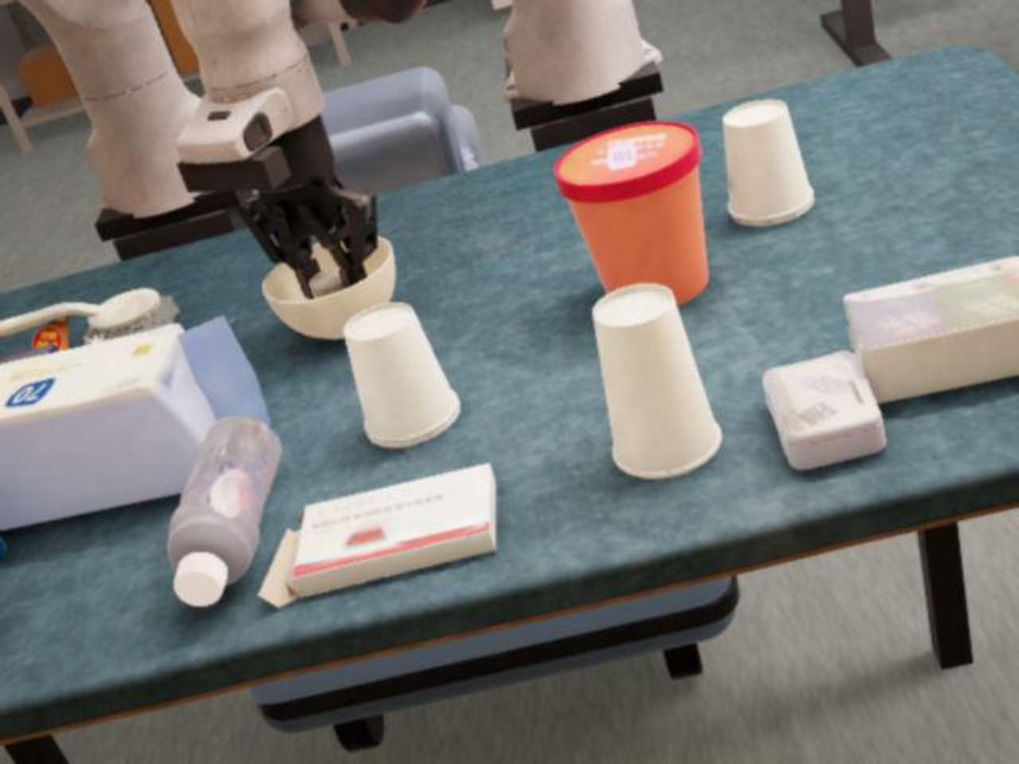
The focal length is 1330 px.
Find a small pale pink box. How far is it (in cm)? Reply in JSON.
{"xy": [819, 403], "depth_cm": 85.8}
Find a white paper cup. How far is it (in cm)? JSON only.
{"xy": [642, 417], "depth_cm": 86.2}
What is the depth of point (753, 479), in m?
0.85
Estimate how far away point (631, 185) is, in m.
1.00
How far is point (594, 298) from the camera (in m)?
1.12
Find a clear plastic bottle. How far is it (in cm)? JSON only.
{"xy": [234, 459], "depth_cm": 93.8}
